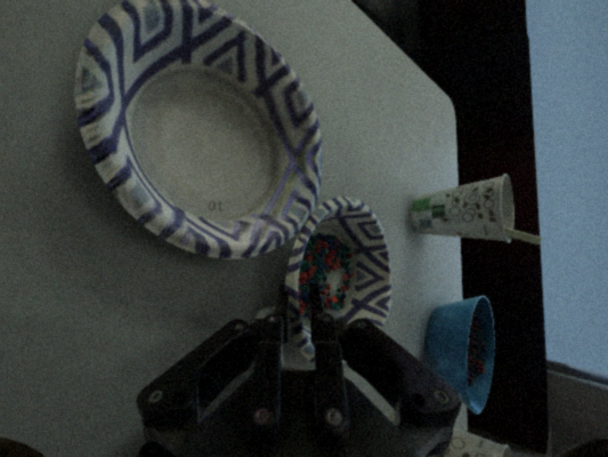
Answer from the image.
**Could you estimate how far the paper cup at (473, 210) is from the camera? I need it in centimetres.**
Roughly 31.9 cm from the viewpoint.

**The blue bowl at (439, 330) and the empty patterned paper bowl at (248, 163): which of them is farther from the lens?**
Looks like the blue bowl.

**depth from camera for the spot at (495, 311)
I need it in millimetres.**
933 mm, roughly.

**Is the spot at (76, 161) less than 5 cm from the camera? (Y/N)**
N.

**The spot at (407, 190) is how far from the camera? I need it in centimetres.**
Maybe 39.0 cm.

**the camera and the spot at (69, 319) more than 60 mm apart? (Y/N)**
Y.

